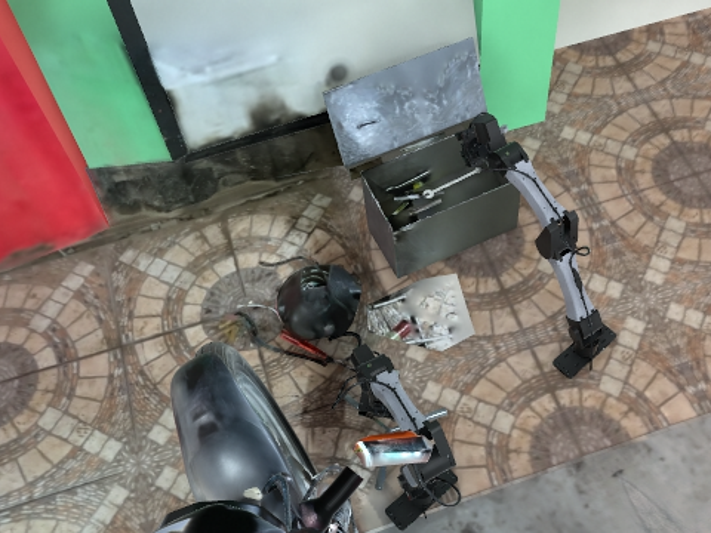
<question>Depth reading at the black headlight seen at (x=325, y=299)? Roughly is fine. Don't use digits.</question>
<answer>two hundred twenty-eight centimetres</answer>
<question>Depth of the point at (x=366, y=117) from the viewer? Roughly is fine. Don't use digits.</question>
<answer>two hundred thirty-one centimetres</answer>
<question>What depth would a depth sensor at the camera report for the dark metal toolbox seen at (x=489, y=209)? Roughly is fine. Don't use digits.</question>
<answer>two hundred forty centimetres</answer>
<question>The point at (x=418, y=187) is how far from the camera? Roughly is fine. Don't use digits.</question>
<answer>two hundred fifty-four centimetres</answer>
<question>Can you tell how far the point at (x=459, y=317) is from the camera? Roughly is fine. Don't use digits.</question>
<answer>two hundred thirty-eight centimetres</answer>
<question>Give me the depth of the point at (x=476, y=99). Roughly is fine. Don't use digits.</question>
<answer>two hundred forty centimetres</answer>
